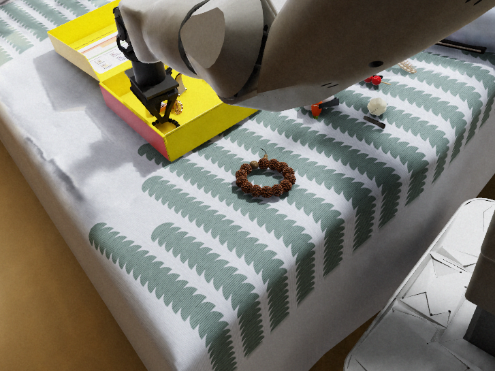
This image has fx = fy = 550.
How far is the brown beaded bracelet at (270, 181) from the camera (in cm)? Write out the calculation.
True span ≈ 9.2 cm
Opposite edges: (243, 163), (286, 191)
Span in the image = √((286 - 243)² + (191 - 163)²) = 51 px
Depth = focal length × true span / span in the image = 550 × 9.2 / 51 = 99.2 cm
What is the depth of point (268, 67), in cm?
45.7
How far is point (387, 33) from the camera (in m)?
0.361
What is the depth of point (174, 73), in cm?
121.4
